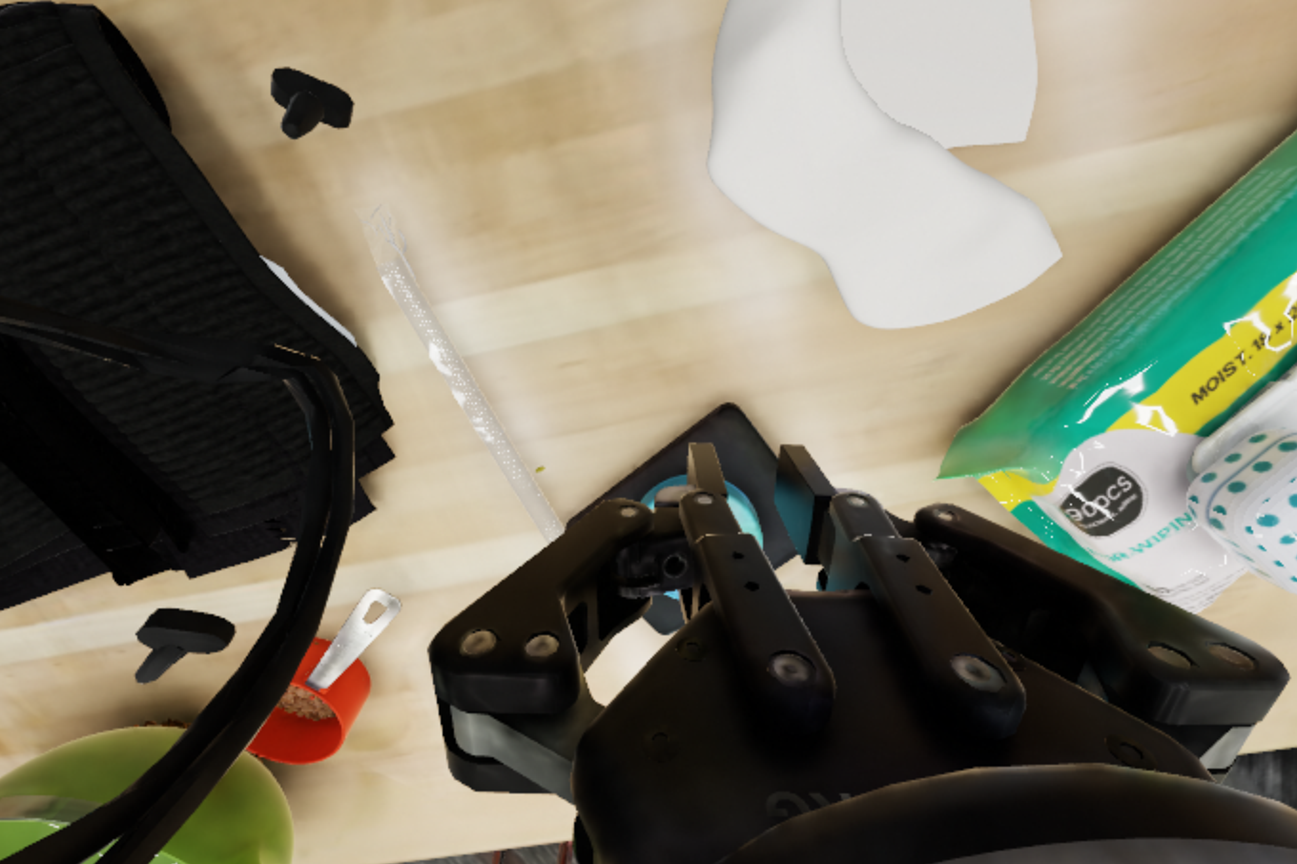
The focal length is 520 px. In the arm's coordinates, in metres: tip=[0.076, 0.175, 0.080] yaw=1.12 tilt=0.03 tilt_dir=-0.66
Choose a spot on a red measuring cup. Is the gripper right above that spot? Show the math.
Red measuring cup: at (349, 691)
Spot straight below the gripper: (709, 383)
Gap right in the picture ≈ -0.213 m
Gap up in the picture ≈ -0.196 m
Picture right, in the arm's axes = (cos(yaw), sin(yaw)) = (cos(1.12), sin(1.12)) = (0.436, 0.900)
Picture up, in the arm's axes = (-sin(yaw), cos(yaw)) = (-0.900, 0.436)
Move = gap right × picture right + gap up × picture up = -0.213 × (0.436, 0.900) + (-0.196) × (-0.900, 0.436) = (0.084, -0.277) m
New position = tip + move = (0.076, 0.175) + (0.084, -0.277) = (0.160, -0.102) m
Distance to move = √(0.084² + (-0.277)²) = 0.289 m
Lined up (within 0.02 m)? 0.289 ≥ 0.02, so no
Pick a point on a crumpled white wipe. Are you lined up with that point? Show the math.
Crumpled white wipe: at (838, 126)
Spot straight below the gripper: (709, 383)
Gap right in the picture ≈ 0.034 m
Gap up in the picture ≈ 0.109 m
Picture right, in the arm's axes = (cos(yaw), sin(yaw)) = (cos(1.12), sin(1.12)) = (0.436, 0.900)
Picture up, in the arm's axes = (-sin(yaw), cos(yaw)) = (-0.900, 0.436)
Move = gap right × picture right + gap up × picture up = 0.034 × (0.436, 0.900) + 0.109 × (-0.900, 0.436) = (-0.083, 0.078) m
New position = tip + move = (0.076, 0.175) + (-0.083, 0.078) = (-0.007, 0.253) m
Distance to move = √((-0.083)² + 0.078²) = 0.114 m
Lined up (within 0.02 m)? 0.114 ≥ 0.02, so no
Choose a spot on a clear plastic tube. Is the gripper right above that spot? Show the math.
Clear plastic tube: at (496, 437)
Spot straight below the gripper: (709, 383)
Gap right in the picture ≈ -0.108 m
Gap up in the picture ≈ -0.027 m
Picture right, in the arm's axes = (cos(yaw), sin(yaw)) = (cos(1.12), sin(1.12)) = (0.436, 0.900)
Picture up, in the arm's axes = (-sin(yaw), cos(yaw)) = (-0.900, 0.436)
Move = gap right × picture right + gap up × picture up = -0.108 × (0.436, 0.900) + (-0.027) × (-0.900, 0.436) = (-0.023, -0.109) m
New position = tip + move = (0.076, 0.175) + (-0.023, -0.109) = (0.053, 0.066) m
Distance to move = √((-0.023)² + (-0.109)²) = 0.111 m
Lined up (within 0.02 m)? 0.111 ≥ 0.02, so no
